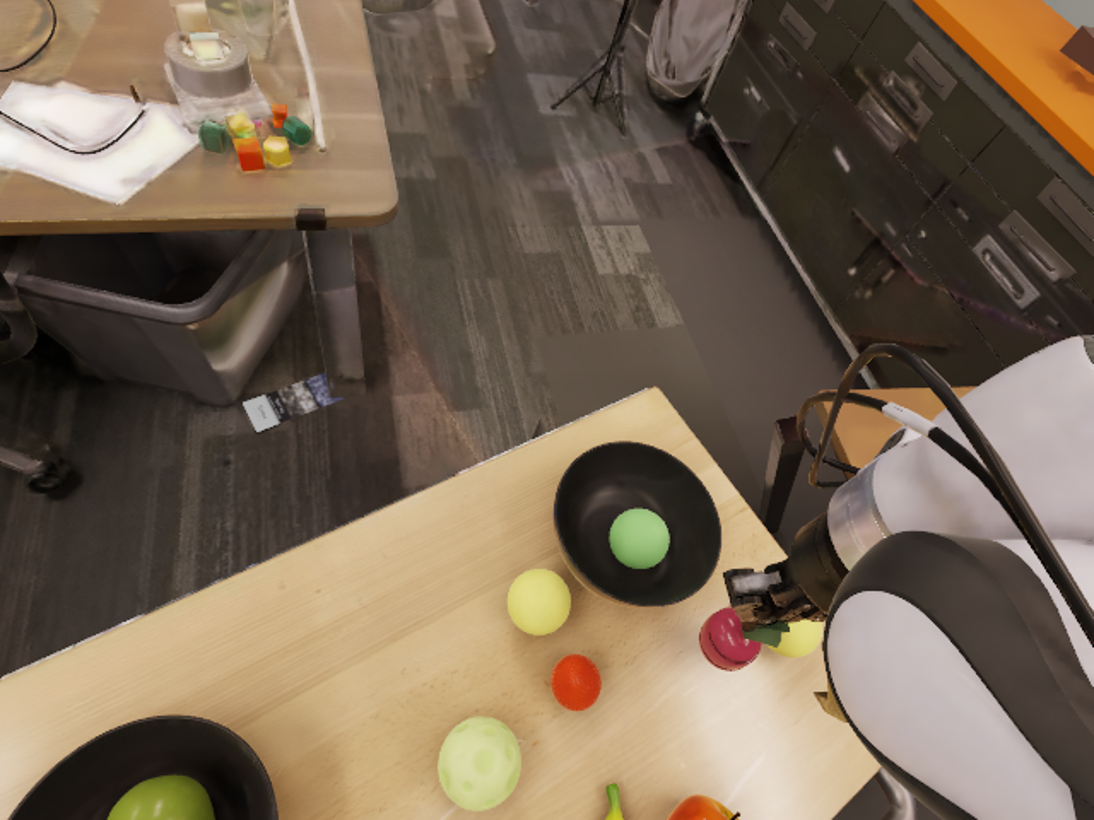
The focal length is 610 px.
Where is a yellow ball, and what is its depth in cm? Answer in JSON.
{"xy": [534, 598], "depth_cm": 53.7}
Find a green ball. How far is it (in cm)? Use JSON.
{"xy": [641, 540], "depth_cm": 58.8}
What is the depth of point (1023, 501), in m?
0.18
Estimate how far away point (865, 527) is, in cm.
34.6
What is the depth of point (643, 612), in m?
0.61
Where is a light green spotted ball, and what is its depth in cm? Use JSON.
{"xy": [476, 771], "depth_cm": 45.2}
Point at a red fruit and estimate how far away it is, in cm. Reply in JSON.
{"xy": [580, 680], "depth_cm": 51.2}
